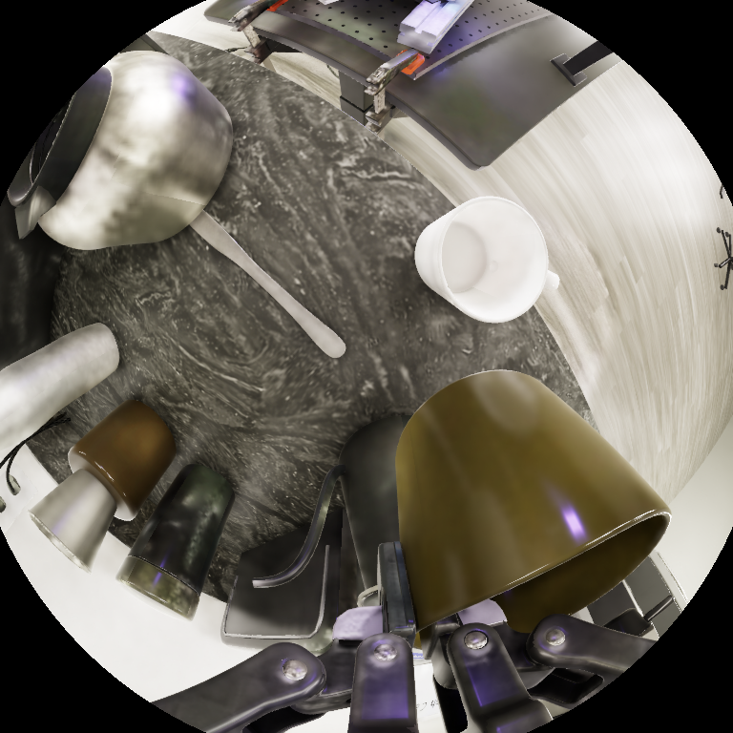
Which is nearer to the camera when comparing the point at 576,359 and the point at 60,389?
the point at 60,389

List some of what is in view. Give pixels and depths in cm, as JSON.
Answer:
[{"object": "dark tapered cylinder", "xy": [187, 518], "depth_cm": 22.1}, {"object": "white mug", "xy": [461, 254], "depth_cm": 20.5}, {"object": "silver metal cup", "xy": [80, 491], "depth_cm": 14.0}, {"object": "brown cylindrical container", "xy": [134, 456], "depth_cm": 20.8}, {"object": "silver water bottle", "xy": [59, 381], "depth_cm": 14.0}]

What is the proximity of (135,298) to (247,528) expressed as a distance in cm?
35.8

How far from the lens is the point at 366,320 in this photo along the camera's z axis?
9.12 inches

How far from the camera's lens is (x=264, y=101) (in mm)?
148

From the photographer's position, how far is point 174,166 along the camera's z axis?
0.11 meters

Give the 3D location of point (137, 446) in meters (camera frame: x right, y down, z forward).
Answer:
(-0.249, 0.087, 0.218)

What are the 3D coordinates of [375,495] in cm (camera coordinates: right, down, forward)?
(0.7, 10.2, 20.2)

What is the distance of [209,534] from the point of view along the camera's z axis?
233 millimetres

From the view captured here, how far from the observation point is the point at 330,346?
236 mm

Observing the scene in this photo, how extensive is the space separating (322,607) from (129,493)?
224mm

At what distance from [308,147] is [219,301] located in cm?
15.5

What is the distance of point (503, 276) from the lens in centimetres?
18.0

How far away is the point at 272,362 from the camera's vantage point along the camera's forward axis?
24.5cm

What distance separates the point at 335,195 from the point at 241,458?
0.29 m

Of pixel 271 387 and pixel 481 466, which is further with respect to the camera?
pixel 271 387

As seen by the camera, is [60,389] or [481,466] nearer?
[481,466]

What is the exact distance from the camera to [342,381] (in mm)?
254
